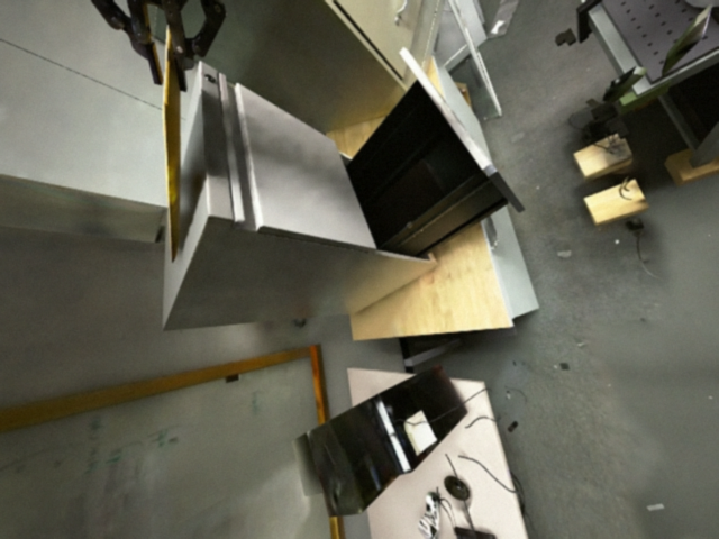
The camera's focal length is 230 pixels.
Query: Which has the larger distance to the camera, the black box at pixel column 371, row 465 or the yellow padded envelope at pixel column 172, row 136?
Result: black box
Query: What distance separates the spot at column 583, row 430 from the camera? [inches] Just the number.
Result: 44.2
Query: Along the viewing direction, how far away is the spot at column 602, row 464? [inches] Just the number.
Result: 42.2
